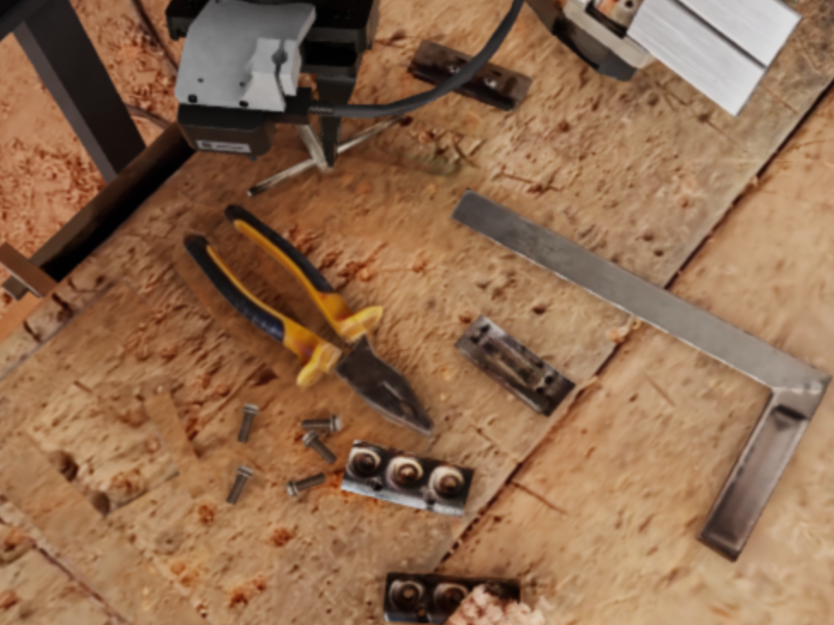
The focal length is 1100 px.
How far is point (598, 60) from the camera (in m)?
0.830
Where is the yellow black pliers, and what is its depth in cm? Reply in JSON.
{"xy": [365, 375], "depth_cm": 74.5}
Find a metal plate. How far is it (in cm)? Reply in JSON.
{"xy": [389, 470], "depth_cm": 73.4}
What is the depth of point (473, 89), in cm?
84.0
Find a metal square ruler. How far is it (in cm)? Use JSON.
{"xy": [742, 511], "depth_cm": 73.0}
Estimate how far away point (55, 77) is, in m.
0.950
